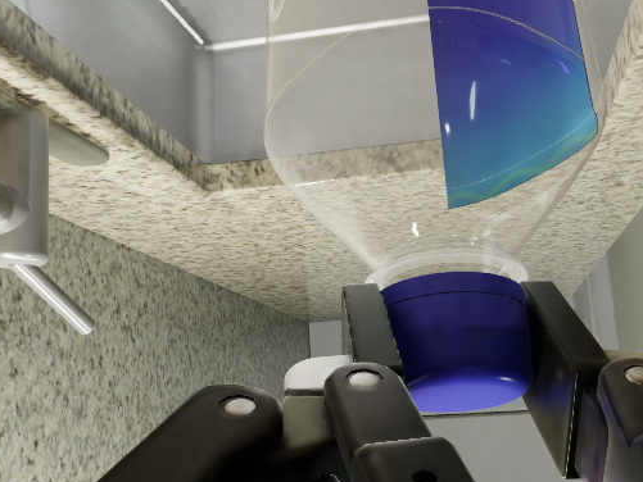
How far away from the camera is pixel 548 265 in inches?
57.26

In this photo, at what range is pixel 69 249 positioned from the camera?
935 mm

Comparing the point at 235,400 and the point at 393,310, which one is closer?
the point at 235,400

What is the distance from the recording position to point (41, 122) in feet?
1.910

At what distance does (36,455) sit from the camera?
827 mm

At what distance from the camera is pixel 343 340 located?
16.7 cm

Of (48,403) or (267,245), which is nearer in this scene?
(48,403)

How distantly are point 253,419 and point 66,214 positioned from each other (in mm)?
840

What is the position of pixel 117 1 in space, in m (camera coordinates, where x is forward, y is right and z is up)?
(0.713, -0.173, 0.203)

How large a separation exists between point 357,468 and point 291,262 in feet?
3.856

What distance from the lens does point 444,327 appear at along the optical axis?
5.88 inches

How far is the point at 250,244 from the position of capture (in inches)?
44.24

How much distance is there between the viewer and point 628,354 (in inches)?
5.64

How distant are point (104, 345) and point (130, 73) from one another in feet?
1.291

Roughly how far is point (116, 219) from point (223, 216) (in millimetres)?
120

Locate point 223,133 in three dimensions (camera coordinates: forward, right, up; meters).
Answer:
(0.886, -0.103, 0.113)

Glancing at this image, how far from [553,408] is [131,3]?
0.677 metres

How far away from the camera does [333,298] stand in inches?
67.65

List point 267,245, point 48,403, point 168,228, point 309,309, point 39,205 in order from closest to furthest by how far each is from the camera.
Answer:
point 39,205 < point 48,403 < point 168,228 < point 267,245 < point 309,309

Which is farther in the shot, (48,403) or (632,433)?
(48,403)

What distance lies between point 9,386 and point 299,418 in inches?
28.98

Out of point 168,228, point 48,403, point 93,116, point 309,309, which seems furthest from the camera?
point 309,309

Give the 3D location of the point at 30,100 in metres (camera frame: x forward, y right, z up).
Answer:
(0.584, -0.202, 0.097)
